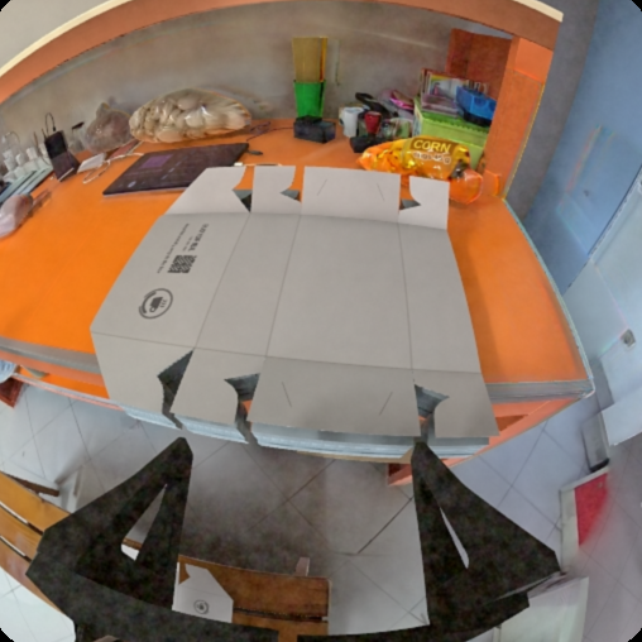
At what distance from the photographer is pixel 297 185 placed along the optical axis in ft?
1.403

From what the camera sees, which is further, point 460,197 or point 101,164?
point 101,164

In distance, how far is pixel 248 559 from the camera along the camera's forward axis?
78.8cm

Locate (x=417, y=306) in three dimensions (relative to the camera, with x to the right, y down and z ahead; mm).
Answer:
(79, -12, 242)

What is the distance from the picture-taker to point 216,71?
1.735 feet

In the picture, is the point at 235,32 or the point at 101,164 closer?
the point at 235,32

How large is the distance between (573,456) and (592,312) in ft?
2.517

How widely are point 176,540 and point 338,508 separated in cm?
98.2

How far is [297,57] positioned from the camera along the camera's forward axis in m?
0.446

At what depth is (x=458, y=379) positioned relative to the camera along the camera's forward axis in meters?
0.202

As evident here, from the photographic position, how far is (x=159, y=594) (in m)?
0.073

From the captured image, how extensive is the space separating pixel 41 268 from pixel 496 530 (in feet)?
1.895

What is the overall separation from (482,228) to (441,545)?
404mm

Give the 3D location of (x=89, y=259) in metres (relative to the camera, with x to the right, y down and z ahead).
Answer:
(-0.326, -0.086, 0.340)

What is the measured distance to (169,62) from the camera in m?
0.492

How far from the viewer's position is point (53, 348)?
0.254 metres

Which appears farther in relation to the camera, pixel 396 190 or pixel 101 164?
pixel 101 164
